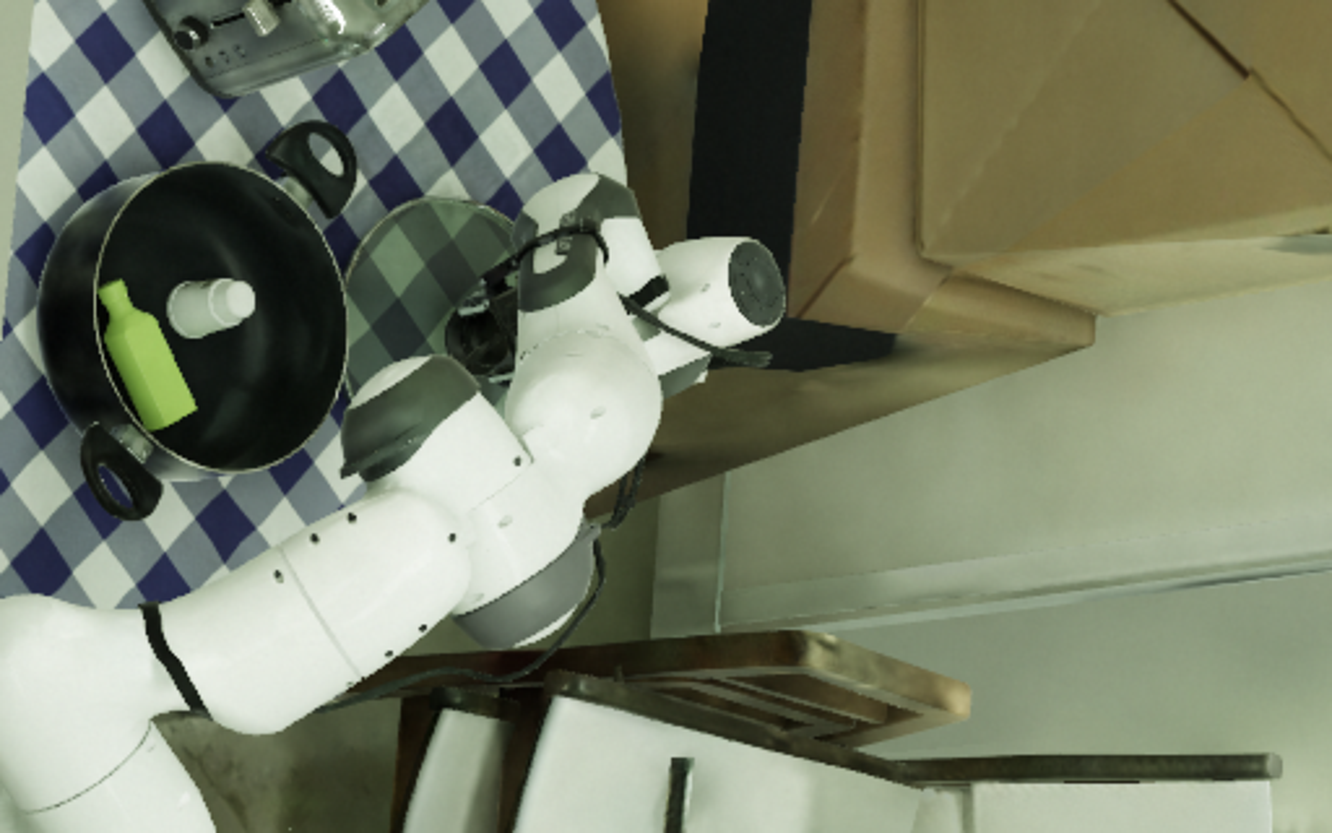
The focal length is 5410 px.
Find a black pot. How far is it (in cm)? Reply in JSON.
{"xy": [266, 238], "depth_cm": 429.3}
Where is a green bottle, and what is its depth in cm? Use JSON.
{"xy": [157, 394], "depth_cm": 421.8}
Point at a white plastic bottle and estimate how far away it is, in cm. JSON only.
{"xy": [217, 300], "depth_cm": 423.1}
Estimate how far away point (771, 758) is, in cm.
485.0
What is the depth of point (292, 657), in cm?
366.8
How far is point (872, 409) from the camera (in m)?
5.11
